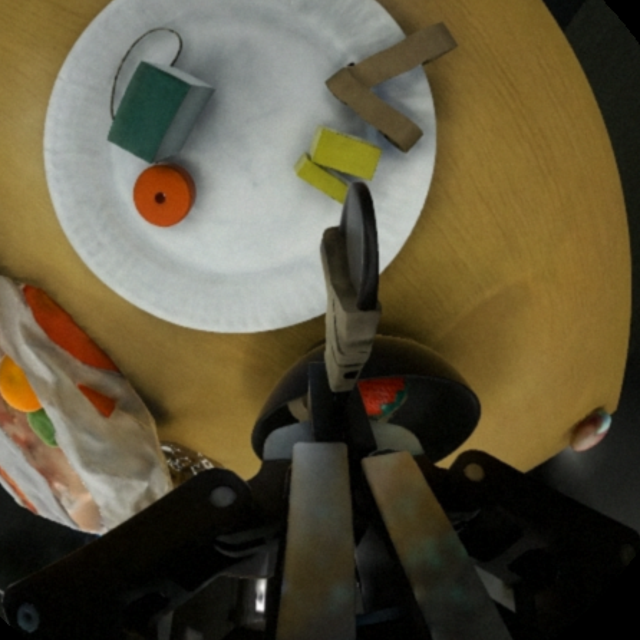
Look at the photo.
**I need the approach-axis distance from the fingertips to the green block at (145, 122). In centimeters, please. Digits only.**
4.3

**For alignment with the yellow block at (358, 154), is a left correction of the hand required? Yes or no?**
No.

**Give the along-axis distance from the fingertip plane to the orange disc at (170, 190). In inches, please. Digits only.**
3.0

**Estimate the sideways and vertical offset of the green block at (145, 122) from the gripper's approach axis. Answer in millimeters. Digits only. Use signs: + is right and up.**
[-74, 95]

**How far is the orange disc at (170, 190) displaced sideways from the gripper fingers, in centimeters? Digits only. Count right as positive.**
-7.7

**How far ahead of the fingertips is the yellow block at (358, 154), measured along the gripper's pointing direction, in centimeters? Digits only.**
4.7

